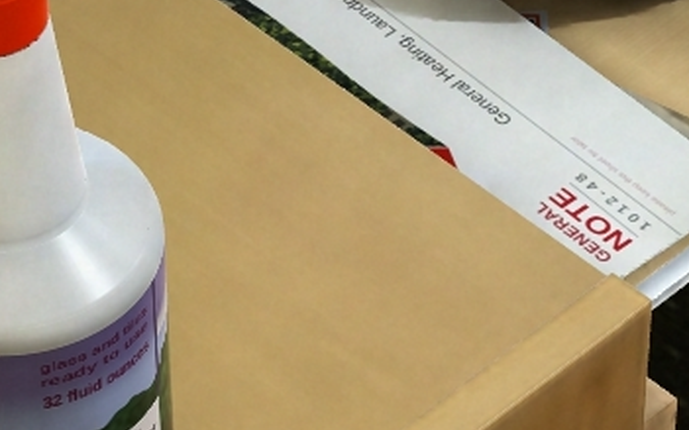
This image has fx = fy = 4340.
Query: What is the depth value of pixel (489, 372)? Report lengths in feet. Return JSON.
Result: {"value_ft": 4.5}
Query: Is it the case that pixel (146, 332) is closer to the camera than pixel (688, 246)? Return JSON.
Result: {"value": true}
Query: So how far away from us is the spray bottle located at (14, 344) in this picture? Report lengths in feet. Return JSON.
Result: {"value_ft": 4.0}
Query: Need to know how much deeper pixel (540, 126) is than pixel (2, 195). Report lengths in feet. Return JSON.
Result: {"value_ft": 1.0}
